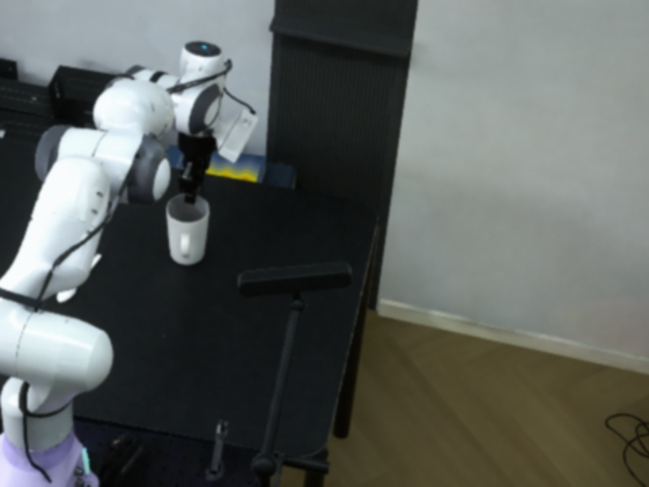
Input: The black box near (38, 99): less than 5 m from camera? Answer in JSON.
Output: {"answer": true}
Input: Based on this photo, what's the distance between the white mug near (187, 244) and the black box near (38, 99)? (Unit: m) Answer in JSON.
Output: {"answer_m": 0.81}
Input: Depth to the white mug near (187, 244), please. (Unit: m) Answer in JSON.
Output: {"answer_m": 3.13}
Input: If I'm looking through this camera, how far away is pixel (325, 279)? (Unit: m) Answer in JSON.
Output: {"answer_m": 2.45}
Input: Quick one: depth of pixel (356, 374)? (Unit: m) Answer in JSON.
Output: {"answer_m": 3.72}
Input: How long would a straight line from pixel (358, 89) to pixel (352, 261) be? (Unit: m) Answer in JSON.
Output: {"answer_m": 0.58}
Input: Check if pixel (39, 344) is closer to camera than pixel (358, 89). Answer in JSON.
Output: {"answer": true}
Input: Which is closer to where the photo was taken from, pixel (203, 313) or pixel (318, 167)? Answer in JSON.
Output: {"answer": "pixel (203, 313)"}
